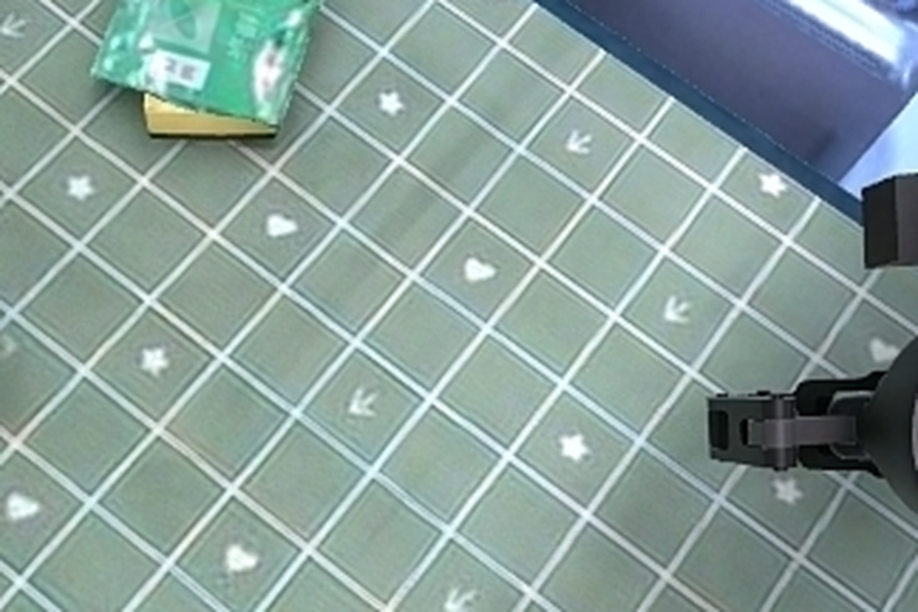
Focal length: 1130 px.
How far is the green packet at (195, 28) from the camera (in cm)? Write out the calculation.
Real span ≈ 10.4 cm
Endpoints: (116, 2), (299, 64)
Span in pixels = √((299 − 116)² + (64 − 2)²) = 193 px
Distance from the camera = focal length × real span / span in pixels = 1130 × 10.4 / 193 = 60.9 cm
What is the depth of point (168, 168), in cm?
60.4
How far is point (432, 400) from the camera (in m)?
0.576
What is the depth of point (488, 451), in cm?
57.1
